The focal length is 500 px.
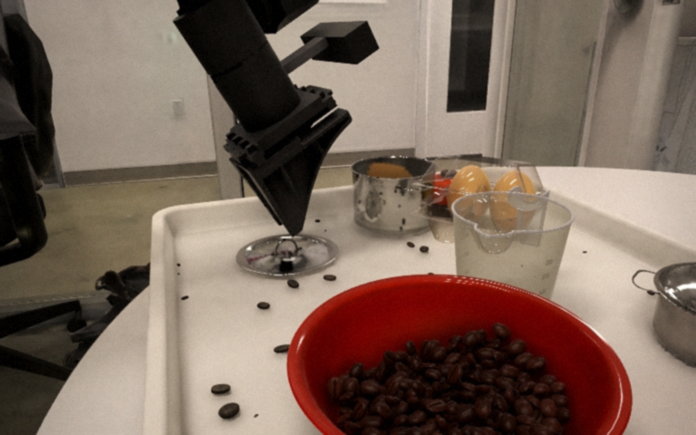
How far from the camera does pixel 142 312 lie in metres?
0.413

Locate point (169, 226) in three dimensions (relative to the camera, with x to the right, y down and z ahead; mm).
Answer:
(-190, 9, 535)

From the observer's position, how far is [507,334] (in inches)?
11.82

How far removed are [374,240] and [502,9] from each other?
1278 millimetres

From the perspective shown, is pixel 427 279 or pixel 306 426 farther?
pixel 427 279

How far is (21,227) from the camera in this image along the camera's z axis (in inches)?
46.71

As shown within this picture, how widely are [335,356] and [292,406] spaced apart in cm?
4.1

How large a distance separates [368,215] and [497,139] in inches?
46.76

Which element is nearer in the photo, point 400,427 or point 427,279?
point 400,427

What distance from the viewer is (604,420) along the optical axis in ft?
0.706

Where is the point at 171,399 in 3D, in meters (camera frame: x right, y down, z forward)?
(-0.098, 0.102, 0.281)

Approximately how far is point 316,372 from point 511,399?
10.3 cm

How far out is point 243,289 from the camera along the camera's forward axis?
434mm

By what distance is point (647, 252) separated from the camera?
1.521ft

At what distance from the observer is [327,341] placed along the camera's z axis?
0.947 ft

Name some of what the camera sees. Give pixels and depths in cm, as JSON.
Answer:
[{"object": "steel pot", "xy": [672, 329], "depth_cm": 33.0}]

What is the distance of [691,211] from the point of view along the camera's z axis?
1.950 ft

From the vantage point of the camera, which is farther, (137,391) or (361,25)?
(361,25)
